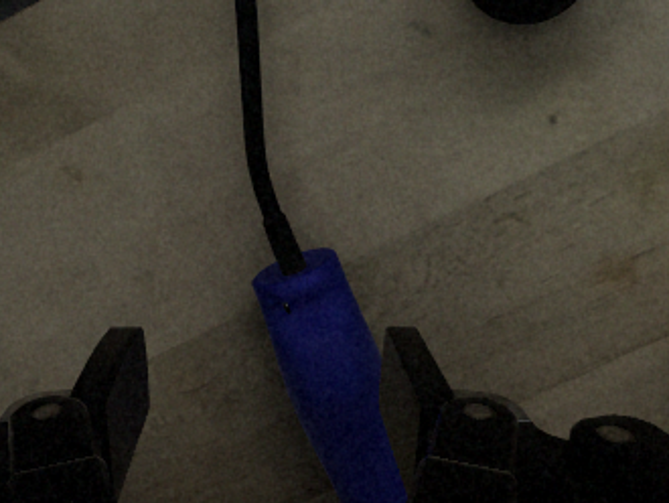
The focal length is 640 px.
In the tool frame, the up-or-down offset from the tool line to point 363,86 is 5.8 centimeters up.
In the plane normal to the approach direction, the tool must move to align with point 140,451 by 5.4 centimeters to the left and 9.1 centimeters down.
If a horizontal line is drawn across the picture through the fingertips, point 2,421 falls below it.
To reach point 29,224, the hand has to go left.
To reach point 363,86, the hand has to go right.
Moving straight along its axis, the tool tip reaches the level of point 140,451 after 10.2 centimeters.
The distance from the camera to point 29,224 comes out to 24.8 centimeters.
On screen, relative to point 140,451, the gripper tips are higher.
